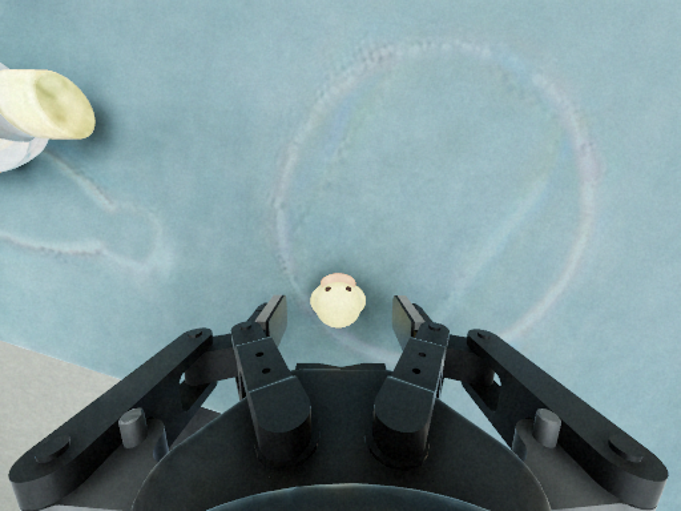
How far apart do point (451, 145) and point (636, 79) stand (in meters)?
0.119

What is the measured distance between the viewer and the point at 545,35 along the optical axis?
0.146m

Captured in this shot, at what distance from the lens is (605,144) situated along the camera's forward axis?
0.523 feet

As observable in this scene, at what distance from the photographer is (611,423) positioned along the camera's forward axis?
0.199 feet

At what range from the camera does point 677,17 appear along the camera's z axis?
145 mm

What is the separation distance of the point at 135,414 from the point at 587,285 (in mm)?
263

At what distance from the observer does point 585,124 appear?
15.7cm

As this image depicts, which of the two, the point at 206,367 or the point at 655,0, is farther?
the point at 655,0

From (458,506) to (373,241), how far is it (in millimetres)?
150

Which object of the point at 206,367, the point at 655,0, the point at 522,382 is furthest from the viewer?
the point at 655,0

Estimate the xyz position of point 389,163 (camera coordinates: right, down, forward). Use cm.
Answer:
(3.2, -6.1, 16.0)

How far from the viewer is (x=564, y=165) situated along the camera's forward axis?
162 mm

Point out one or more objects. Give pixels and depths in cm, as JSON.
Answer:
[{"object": "small yellow toy", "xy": [335, 297], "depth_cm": 14.6}]

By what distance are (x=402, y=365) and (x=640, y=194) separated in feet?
0.724

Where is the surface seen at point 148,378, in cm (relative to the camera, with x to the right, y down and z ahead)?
(-5.9, 3.8, 7.5)

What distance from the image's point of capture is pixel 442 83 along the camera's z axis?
0.151 meters

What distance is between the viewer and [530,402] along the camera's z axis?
7.1 centimetres

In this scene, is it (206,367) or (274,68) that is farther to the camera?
(274,68)
